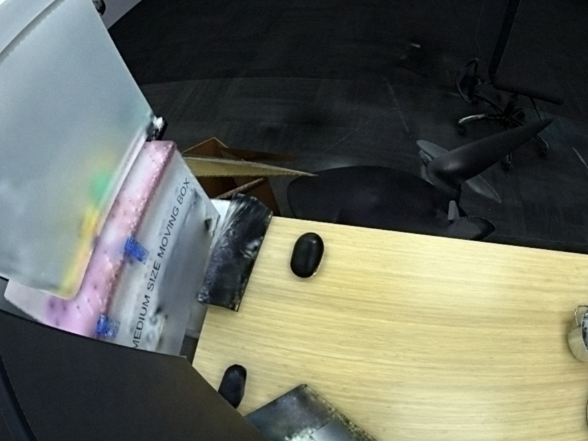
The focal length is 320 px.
Input: Pick the nearer of the black computer mouse located at column 305, row 258 and the office chair located at column 528, row 67.
Output: black computer mouse
Input: Quick check: width of the black rectangular block located at column 248, row 226? I need it in inches.
Output: 3.4
Input: To pick up the black computer mouse located at column 305, row 258, how wide is it across? I need it in inches.
Output: 2.3
Input: I'm curious how long the black computer mouse located at column 305, row 258 is. I need it in inches.
Output: 3.6
Input: How far into the scene is the black rectangular block located at column 248, row 226, counting from the camera? I need it in inches.
Output: 25.1
